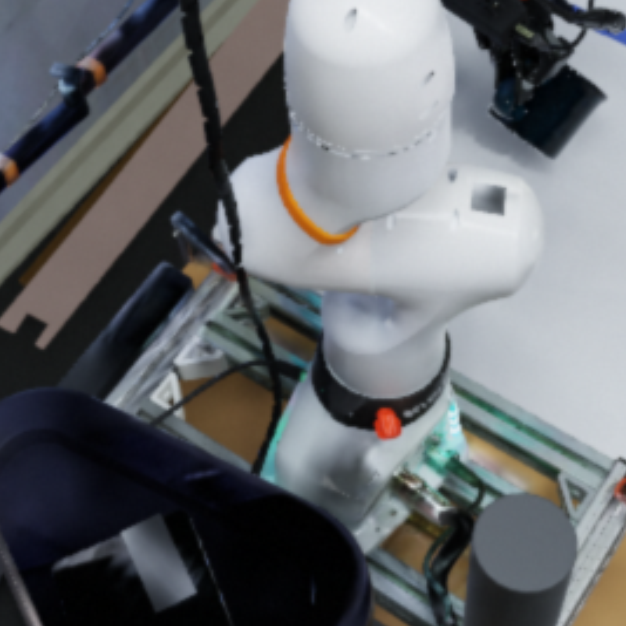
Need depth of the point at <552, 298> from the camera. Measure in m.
1.46
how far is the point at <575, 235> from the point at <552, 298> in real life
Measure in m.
0.09
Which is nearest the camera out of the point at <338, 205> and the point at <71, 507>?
point at <338, 205>
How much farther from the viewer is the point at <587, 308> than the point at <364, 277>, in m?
0.42
